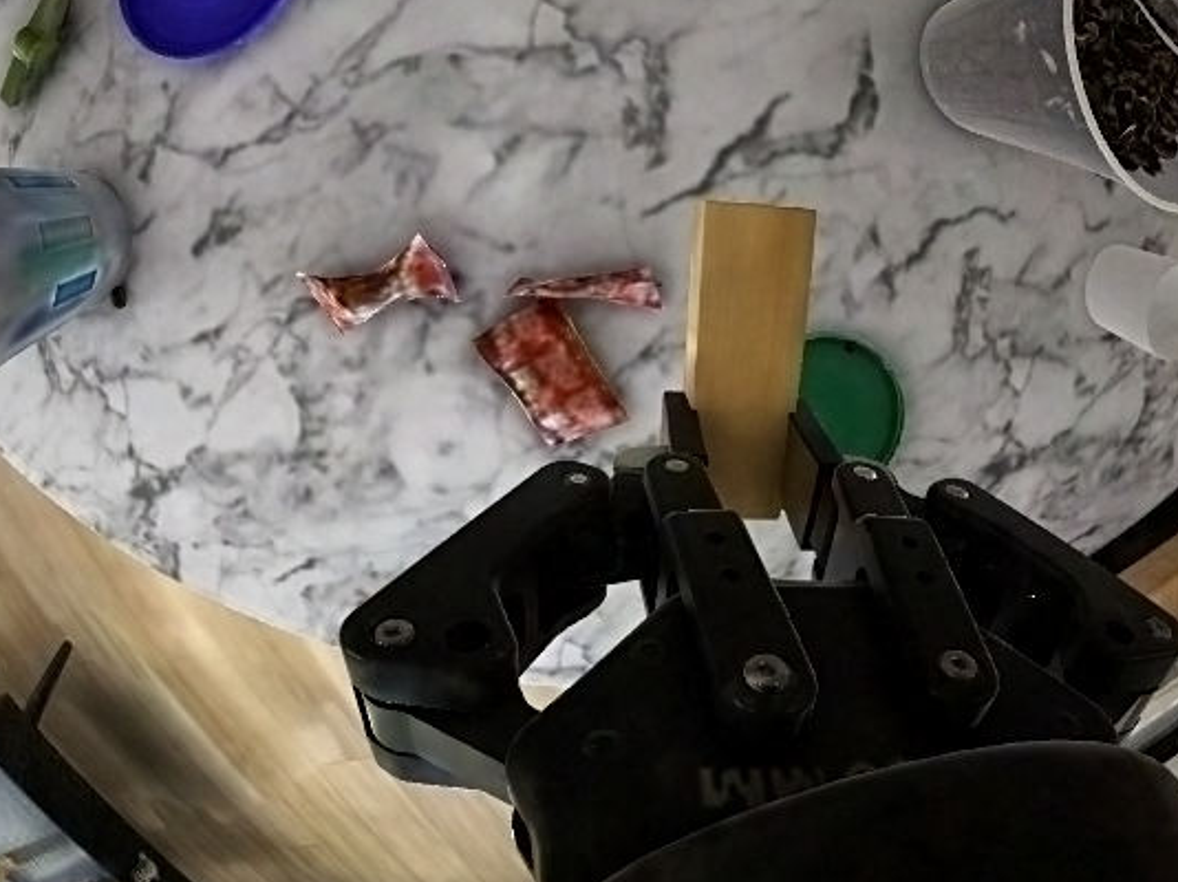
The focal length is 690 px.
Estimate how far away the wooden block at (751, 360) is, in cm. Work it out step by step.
Actual size ≈ 2.6 cm
Opposite edges: (686, 356), (800, 364)
Size in pixels = sqrt((800 - 686)^2 + (364 - 356)^2) = 114 px
Distance = focal length * actual size / size in pixels = 690 * 2.6 / 114 = 15.7 cm
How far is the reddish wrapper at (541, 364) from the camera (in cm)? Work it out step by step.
Actual size ≈ 6.0 cm
Opposite edges: (511, 315), (584, 434)
Size in pixels = sqrt((584 - 511)^2 + (434 - 315)^2) = 140 px
Distance = focal length * actual size / size in pixels = 690 * 6.0 / 140 = 29.6 cm
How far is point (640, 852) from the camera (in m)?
0.062
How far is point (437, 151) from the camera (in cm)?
23.9
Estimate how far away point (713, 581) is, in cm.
9.0
